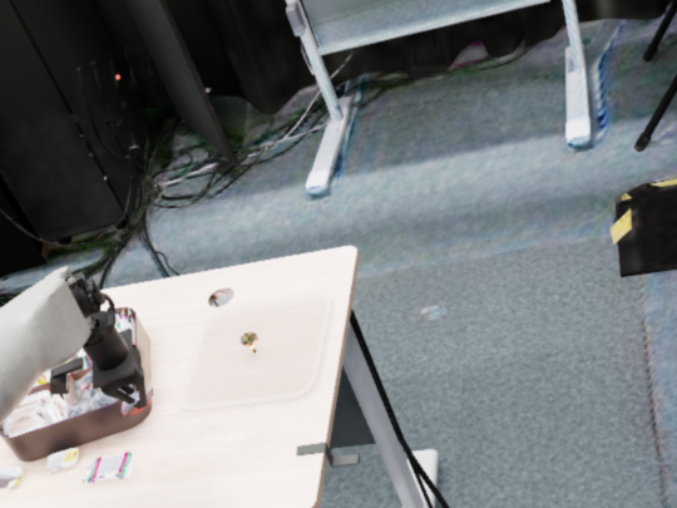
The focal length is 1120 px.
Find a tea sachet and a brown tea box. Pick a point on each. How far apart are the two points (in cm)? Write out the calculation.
Tea sachet: pixel (122, 470), depth ≈ 178.2 cm
Brown tea box: pixel (98, 418), depth ≈ 183.4 cm
Offset across the image ≈ 9.4 cm
Depth offset = 183.4 - 178.2 = 5.2 cm
Total distance = sqrt(offset across the image^2 + depth offset^2) = sqrt(9.4^2 + 5.2^2) = 10.7 cm
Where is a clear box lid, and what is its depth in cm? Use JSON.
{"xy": [266, 369], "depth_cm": 183.5}
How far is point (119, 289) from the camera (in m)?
2.164
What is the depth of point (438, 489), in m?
2.354
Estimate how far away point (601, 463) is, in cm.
225.7
